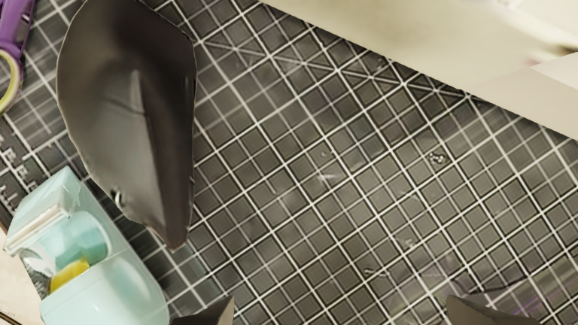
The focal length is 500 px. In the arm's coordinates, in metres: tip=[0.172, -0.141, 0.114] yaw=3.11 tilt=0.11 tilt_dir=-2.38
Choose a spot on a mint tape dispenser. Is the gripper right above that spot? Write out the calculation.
Mint tape dispenser: pixel (62, 262)
Where the gripper would land: (308, 245)
Error right in the picture ≈ -0.118 m
Error up in the picture ≈ -0.003 m
Picture right, in the arm's axes = (cos(yaw), sin(yaw)) = (cos(3.11), sin(3.11)) = (-1.000, 0.032)
Picture up, in the arm's axes = (-sin(yaw), cos(yaw)) = (-0.032, -1.000)
Move = error right × picture right + error up × picture up = -0.118 × (-1.000, 0.032) + (-0.003) × (-0.032, -1.000) = (0.118, -0.001) m
Goal = tip + move = (0.172, -0.141) + (0.118, -0.001) = (0.290, -0.142) m
Distance to move = √(0.118² + (-0.001)²) = 0.118 m
Lined up (within 0.02 m)? 0.118 ≥ 0.02, so no
